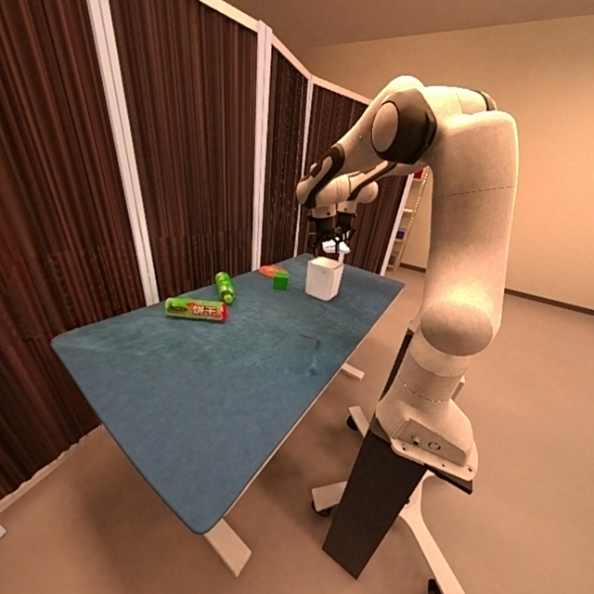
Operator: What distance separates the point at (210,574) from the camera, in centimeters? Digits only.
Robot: 81.5
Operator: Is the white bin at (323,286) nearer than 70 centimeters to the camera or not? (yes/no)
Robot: no
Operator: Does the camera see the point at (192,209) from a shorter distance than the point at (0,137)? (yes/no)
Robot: no
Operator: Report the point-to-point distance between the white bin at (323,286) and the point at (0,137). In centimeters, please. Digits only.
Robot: 107.4
